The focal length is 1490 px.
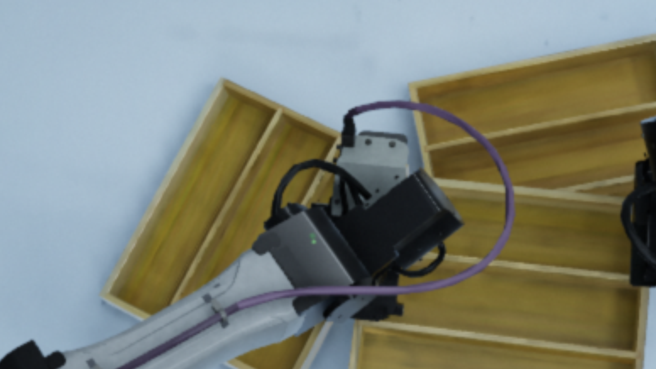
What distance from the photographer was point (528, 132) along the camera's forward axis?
146.1 centimetres

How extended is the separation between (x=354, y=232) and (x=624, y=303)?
332 millimetres

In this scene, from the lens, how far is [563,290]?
1.35m

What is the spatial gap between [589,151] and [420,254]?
0.39m

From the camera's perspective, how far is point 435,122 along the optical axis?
1.50m

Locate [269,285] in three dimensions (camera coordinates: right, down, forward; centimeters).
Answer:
(-4.2, 7.2, 106.0)

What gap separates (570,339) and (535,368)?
0.04 meters

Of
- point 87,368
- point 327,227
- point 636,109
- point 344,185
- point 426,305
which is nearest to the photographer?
point 87,368

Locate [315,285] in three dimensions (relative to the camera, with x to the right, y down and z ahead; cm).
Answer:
(-0.9, 7.2, 106.6)

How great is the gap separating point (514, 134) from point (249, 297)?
0.49 meters

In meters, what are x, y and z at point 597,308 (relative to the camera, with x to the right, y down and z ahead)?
(0.241, 0.111, 1.346)

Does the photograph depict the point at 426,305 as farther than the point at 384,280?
Yes

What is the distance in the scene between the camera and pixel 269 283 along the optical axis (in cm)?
106.1

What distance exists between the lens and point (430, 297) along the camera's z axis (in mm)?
1363

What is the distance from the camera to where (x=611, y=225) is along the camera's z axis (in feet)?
4.48

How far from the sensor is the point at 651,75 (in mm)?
1495

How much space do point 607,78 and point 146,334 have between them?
0.65m

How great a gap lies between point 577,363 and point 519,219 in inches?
5.53

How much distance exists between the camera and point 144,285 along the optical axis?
1483mm

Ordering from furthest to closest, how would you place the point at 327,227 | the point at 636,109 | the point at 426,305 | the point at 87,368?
the point at 636,109 > the point at 426,305 > the point at 327,227 > the point at 87,368

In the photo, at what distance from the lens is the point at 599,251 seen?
1360mm

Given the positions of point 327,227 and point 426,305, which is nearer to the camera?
point 327,227
